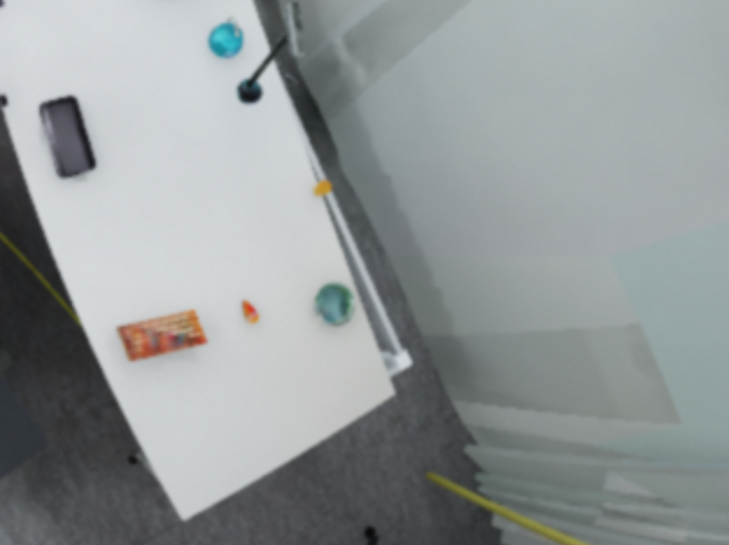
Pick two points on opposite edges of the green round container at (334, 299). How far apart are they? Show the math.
Physical span ≈ 14.0 cm
Opposite edges: (334, 281), (334, 326)
Span in pixels = 326 − 281 = 45 px
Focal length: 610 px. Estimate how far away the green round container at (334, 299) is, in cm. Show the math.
Distance from the camera = focal length × physical span ÷ span in pixels = 610 × 14.0 ÷ 45 = 189.8 cm
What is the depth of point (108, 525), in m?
2.038
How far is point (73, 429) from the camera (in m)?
2.076
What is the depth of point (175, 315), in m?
1.578
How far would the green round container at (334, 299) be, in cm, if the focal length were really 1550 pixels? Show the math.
Distance from the camera = focal length × physical span ÷ span in pixels = 1550 × 14.0 ÷ 45 = 482.2 cm
